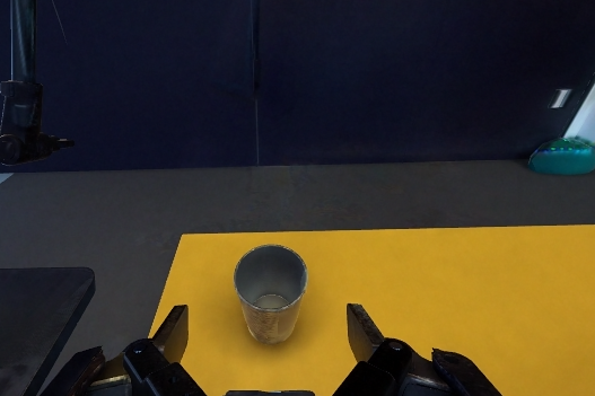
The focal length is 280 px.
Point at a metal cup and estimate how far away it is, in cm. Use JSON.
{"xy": [278, 284], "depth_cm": 29.0}
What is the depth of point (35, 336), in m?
0.272
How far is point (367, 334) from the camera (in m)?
0.125
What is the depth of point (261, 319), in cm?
22.6
